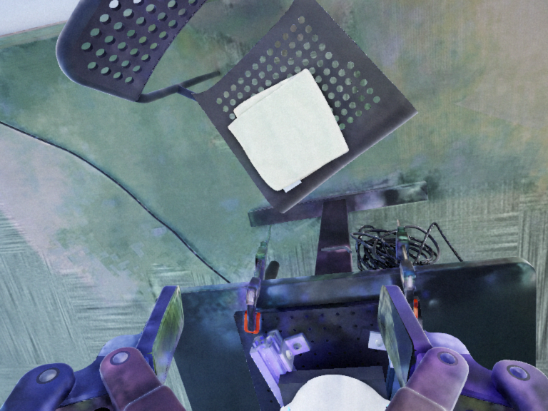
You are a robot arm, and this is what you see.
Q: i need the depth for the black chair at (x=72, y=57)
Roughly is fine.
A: approx. 0.48 metres
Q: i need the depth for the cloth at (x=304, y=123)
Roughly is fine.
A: approx. 0.76 metres
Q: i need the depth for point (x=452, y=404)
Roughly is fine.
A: approx. 0.09 metres
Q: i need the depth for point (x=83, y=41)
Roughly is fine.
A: approx. 0.47 metres
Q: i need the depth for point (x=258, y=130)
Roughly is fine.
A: approx. 0.78 metres
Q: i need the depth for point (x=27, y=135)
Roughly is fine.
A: approx. 1.37 metres
